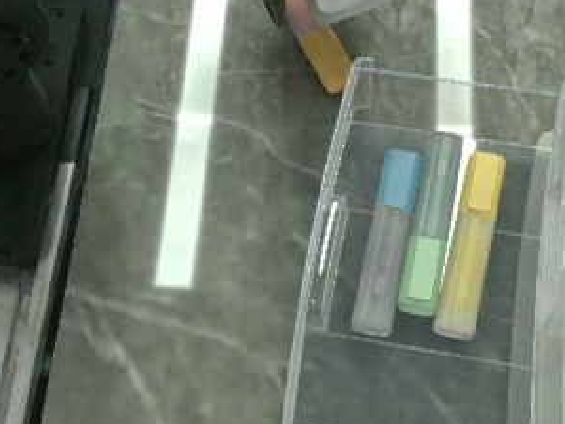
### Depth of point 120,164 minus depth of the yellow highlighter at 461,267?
7.3 centimeters

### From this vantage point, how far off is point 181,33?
60.0 centimeters

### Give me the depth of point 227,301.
51.5 centimeters

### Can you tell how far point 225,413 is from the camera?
48.6 centimeters

